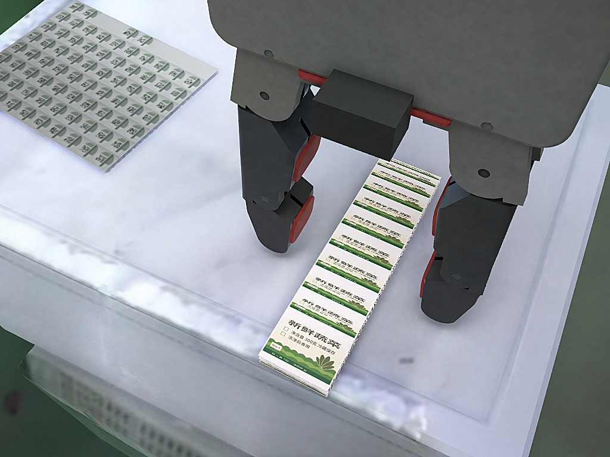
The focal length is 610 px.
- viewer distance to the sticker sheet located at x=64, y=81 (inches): 22.5
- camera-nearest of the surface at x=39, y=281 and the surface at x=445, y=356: surface at x=445, y=356
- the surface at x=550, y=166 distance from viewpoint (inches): 20.4
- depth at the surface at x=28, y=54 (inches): 23.3
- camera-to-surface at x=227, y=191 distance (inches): 19.8
